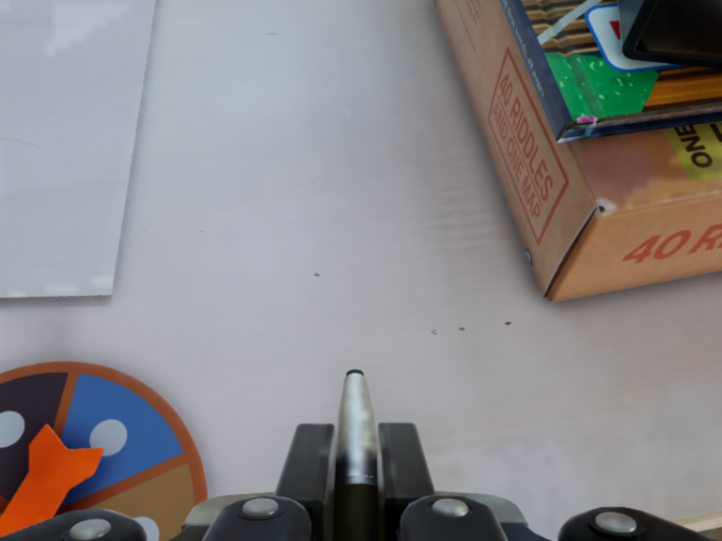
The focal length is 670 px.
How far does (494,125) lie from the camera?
24.7 centimetres

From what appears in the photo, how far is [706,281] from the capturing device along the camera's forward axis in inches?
9.22

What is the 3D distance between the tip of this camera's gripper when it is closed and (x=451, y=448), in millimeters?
84

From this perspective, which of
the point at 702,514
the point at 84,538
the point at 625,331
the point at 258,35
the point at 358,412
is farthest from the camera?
the point at 258,35

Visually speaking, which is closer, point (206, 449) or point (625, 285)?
point (206, 449)

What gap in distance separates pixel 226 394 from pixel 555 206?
0.386 ft

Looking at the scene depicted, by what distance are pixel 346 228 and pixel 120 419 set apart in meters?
0.098

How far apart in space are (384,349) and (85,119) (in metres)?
0.147

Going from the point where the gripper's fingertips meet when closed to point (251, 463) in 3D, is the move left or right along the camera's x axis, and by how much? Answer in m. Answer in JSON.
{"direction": "left", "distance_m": 0.032}

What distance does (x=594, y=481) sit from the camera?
20.1 centimetres

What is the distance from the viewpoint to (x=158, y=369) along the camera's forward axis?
0.214 metres

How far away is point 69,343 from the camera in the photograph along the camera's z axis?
0.218 meters

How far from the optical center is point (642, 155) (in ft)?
0.632

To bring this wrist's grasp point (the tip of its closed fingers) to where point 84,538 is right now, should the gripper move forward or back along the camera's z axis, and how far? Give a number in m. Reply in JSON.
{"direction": "back", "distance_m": 0.053}

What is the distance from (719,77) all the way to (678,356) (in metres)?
0.088

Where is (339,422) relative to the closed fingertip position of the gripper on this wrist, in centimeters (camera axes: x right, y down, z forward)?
(-0.3, -0.9, 0.6)

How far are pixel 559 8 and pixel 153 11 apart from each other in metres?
0.173

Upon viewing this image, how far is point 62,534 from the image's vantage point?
0.075 m

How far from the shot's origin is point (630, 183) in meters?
0.188

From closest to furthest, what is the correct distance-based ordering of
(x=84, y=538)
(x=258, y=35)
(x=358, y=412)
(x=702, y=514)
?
(x=84, y=538) → (x=358, y=412) → (x=702, y=514) → (x=258, y=35)

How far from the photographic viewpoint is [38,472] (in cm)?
18.9

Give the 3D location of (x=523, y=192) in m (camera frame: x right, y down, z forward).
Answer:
(0.055, -0.027, 0.229)

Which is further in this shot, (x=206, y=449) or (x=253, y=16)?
(x=253, y=16)

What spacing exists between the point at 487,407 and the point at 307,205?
96mm

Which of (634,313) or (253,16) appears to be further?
(253,16)

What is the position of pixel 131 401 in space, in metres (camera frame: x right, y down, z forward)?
(-0.070, 0.040, 0.206)

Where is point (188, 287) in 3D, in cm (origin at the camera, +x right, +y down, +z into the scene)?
(-5.9, 0.6, 22.8)
